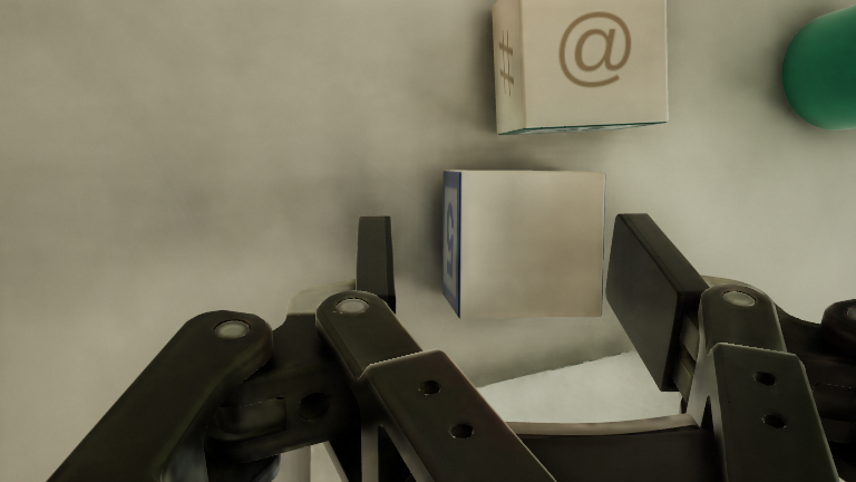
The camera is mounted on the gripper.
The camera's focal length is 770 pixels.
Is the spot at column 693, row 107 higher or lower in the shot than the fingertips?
Higher
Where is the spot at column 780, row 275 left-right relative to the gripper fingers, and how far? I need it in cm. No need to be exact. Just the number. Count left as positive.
-7
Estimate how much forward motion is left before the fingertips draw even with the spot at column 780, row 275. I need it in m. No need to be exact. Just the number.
0.01
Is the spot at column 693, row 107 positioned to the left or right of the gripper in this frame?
right
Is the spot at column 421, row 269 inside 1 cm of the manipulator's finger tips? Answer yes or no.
No
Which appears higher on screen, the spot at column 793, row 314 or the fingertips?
The fingertips
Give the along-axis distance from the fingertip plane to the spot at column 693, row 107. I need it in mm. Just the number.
23
